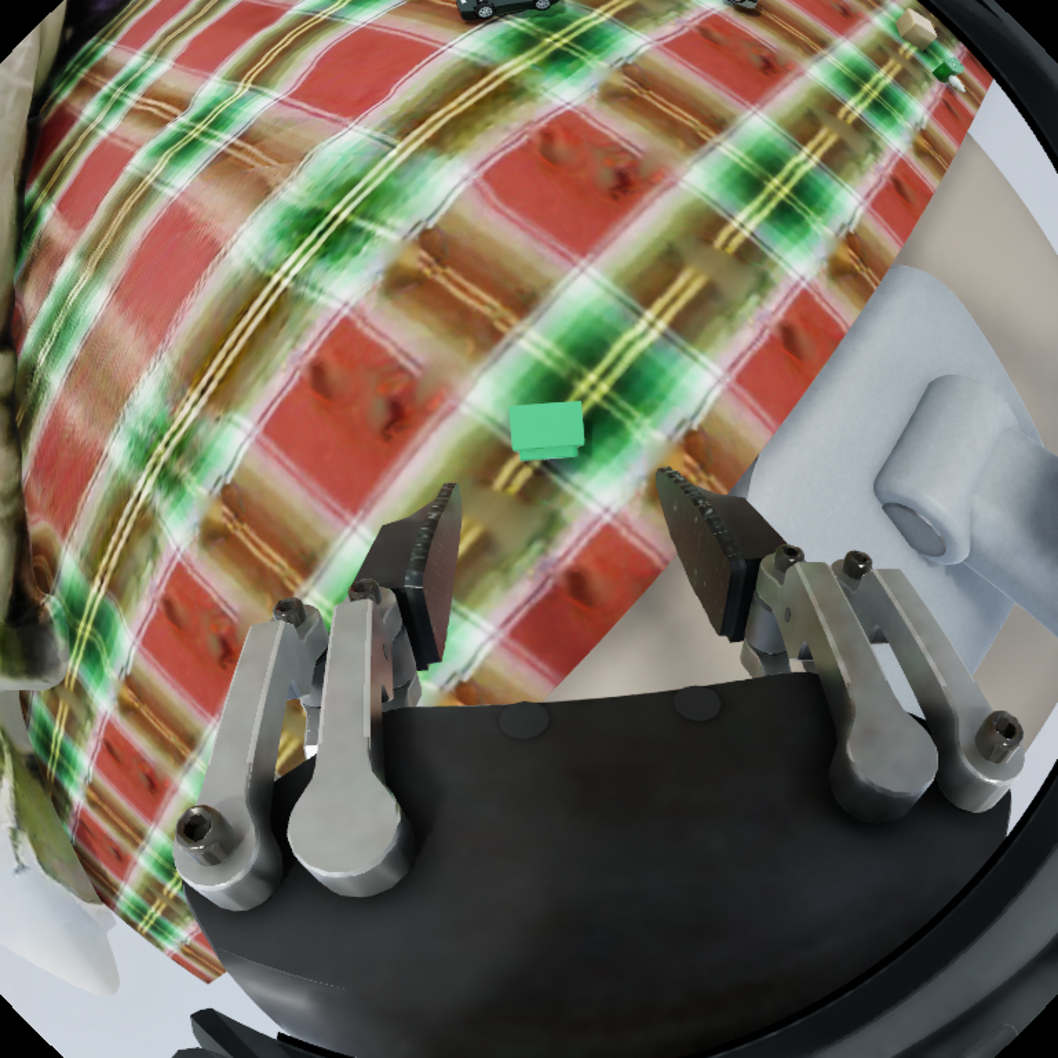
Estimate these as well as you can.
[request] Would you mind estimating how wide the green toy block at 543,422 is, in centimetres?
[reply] 2.9cm.
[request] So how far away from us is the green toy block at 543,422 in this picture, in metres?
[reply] 0.187m.
